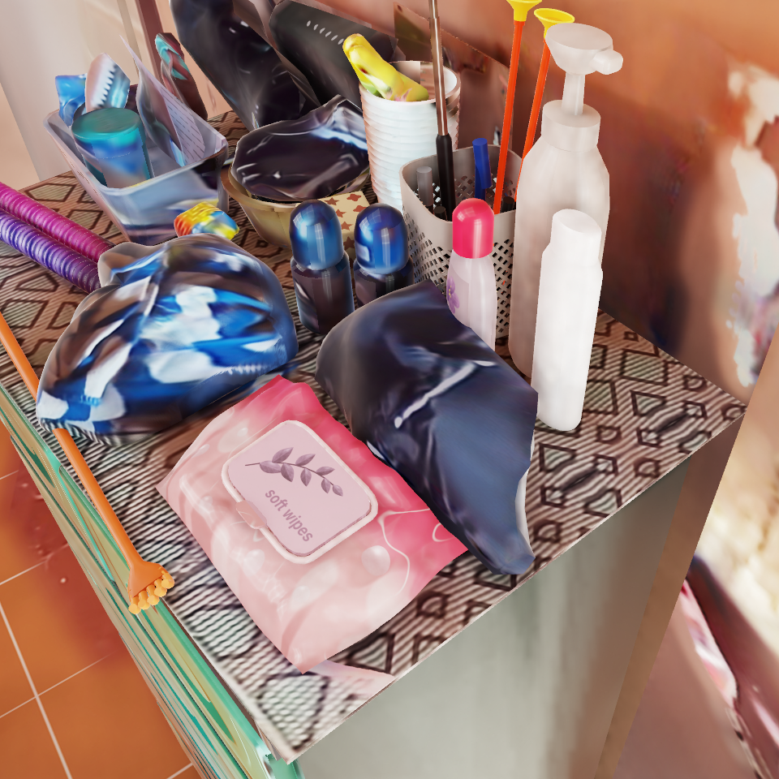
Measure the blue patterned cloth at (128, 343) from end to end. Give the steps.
Actual span ≈ 18.3 cm
Opposite edges: (37, 394), (268, 267)
Apparent span = √((268 − 37)² + (394 − 267)²) = 264 px
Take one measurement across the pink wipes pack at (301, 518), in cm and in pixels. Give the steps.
Actual span ≈ 11.1 cm
Opposite edges: (228, 585), (373, 455)
Apparent span = √((373 − 228)² + (585 − 455)²) = 195 px
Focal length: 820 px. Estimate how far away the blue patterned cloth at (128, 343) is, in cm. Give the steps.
Distance = focal length × actual span / apparent span = 820 × 18.3 / 264 = 56.8 cm
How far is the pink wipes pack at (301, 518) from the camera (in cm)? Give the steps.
Distance = focal length × actual span / apparent span = 820 × 11.1 / 195 = 46.7 cm
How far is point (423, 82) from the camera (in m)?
0.641
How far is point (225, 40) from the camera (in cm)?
75.0
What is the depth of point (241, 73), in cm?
74.6
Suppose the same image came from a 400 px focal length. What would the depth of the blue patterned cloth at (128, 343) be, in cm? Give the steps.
Distance = focal length × actual span / apparent span = 400 × 18.3 / 264 = 27.7 cm
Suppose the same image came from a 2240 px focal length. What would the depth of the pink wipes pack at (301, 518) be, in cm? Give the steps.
Distance = focal length × actual span / apparent span = 2240 × 11.1 / 195 = 127.5 cm
